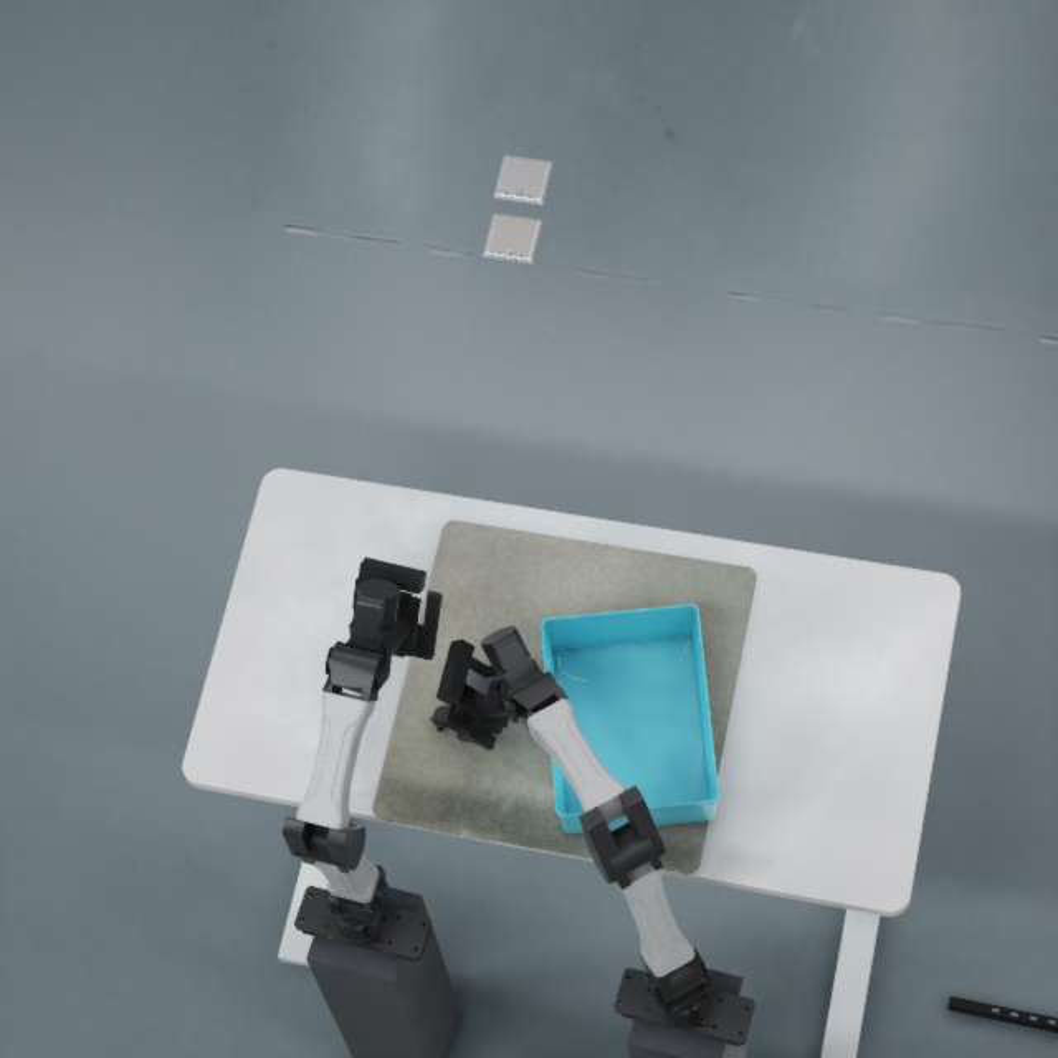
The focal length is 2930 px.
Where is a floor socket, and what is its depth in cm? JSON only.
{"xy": [511, 179], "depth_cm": 568.9}
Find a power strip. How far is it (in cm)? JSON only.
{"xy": [964, 1005], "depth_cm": 488.3}
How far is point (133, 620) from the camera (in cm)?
534.0
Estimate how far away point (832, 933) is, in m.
4.98
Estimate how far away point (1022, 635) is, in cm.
519.5
